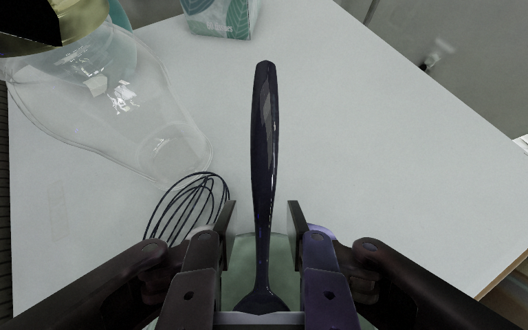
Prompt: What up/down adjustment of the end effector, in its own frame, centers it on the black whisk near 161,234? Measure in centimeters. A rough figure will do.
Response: 4 cm down

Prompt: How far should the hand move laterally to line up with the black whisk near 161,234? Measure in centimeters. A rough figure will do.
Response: 9 cm to the left

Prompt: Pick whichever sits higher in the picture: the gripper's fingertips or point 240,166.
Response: point 240,166

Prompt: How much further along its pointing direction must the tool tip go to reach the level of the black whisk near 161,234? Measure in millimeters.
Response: about 29 mm

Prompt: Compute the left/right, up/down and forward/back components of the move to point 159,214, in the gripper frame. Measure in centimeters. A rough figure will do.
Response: 12 cm to the left; 4 cm down; 8 cm forward

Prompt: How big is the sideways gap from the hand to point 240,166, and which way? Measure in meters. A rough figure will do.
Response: 0.03 m to the left

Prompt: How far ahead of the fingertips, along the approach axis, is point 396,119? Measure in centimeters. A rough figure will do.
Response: about 16 cm

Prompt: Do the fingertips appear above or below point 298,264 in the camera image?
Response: above

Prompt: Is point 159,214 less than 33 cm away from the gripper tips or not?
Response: yes

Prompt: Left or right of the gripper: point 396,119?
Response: right

